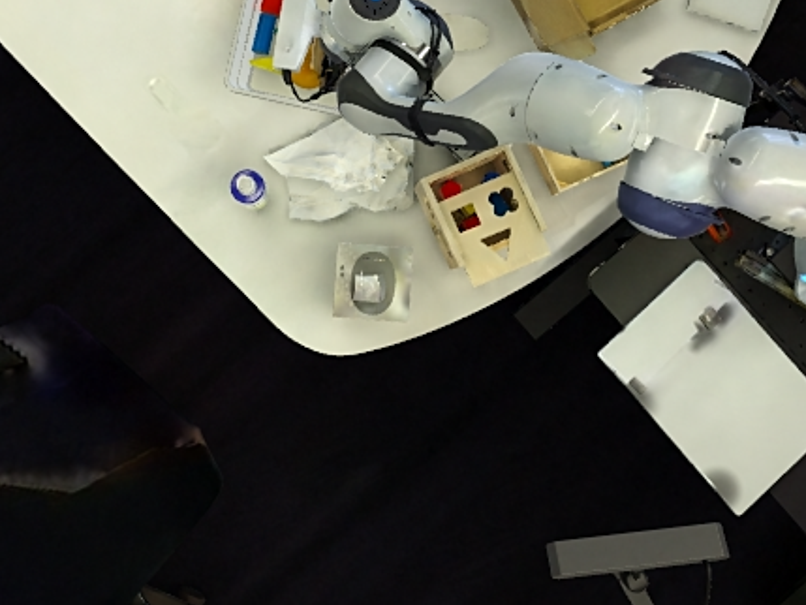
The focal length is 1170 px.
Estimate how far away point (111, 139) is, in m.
1.88
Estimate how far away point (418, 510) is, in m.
2.52
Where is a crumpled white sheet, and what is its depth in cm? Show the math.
Position in the image: (363, 171)
Edges: (286, 175), (413, 157)
Apparent size = √((413 - 286)² + (175 - 157)²) = 128 px
Real size ≈ 20.4 cm
Distance = focal length × real size / apparent size = 1170 × 20.4 / 128 = 186.5 cm
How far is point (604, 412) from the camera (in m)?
2.52
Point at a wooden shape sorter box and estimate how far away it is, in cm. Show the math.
Position in the image: (500, 235)
Edges: (459, 161), (509, 272)
Apparent size = √((509 - 459)² + (272 - 161)²) = 122 px
Real size ≈ 17.5 cm
Distance = focal length × real size / apparent size = 1170 × 17.5 / 122 = 167.8 cm
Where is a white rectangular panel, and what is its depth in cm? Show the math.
Position in the image: (694, 359)
Edges: (646, 304), (789, 467)
Apparent size = √((789 - 646)² + (467 - 304)²) = 217 px
Real size ≈ 29.4 cm
Distance = focal length × real size / apparent size = 1170 × 29.4 / 217 = 158.5 cm
